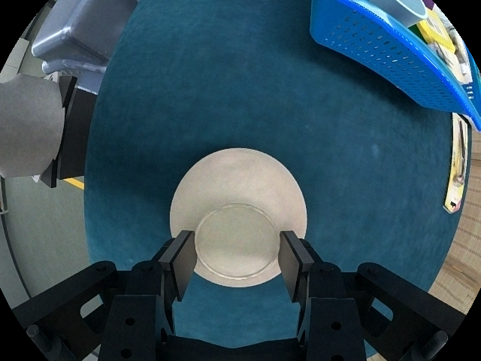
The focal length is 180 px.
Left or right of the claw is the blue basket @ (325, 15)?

right

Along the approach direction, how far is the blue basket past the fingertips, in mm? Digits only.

19

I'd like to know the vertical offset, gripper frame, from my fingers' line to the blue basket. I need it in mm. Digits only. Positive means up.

172

